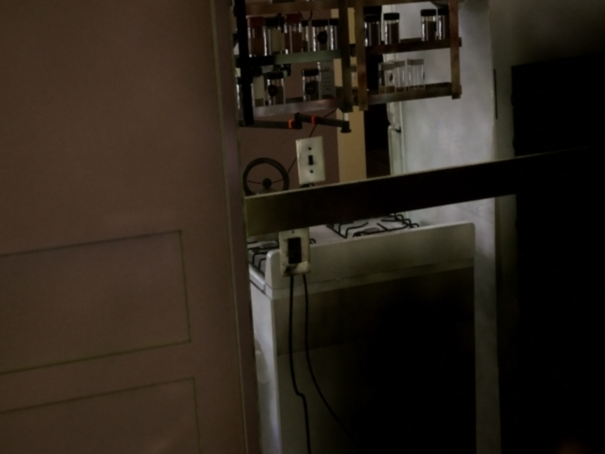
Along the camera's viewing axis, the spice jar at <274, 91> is three hundred twenty centimetres out.
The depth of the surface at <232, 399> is three hundred fourteen centimetres.
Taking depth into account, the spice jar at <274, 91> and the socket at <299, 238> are thirty-nine centimetres apart.
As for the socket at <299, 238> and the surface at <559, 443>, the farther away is the surface at <559, 443>.
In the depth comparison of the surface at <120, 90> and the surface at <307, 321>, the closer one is the surface at <120, 90>.
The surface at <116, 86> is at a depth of two hundred eighty-six centimetres.
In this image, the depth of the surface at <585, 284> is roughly three hundred seventy centimetres.
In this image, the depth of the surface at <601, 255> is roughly three hundred sixty-nine centimetres.
